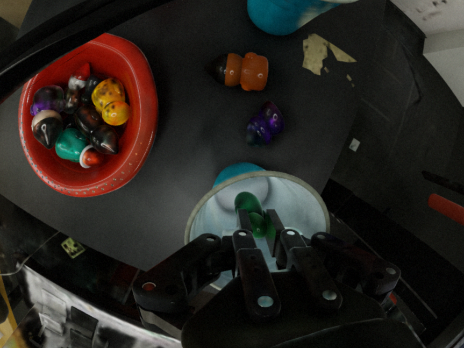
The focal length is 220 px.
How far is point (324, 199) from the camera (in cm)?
60.4
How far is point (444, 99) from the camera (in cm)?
83.0
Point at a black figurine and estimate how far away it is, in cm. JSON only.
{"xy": [95, 132], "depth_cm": 18.8}
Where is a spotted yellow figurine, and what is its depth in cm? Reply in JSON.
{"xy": [111, 112], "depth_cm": 18.3}
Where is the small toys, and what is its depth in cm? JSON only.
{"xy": [51, 100], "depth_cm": 16.8}
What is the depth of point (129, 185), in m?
0.247
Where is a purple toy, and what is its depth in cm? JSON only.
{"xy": [273, 118], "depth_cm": 20.0}
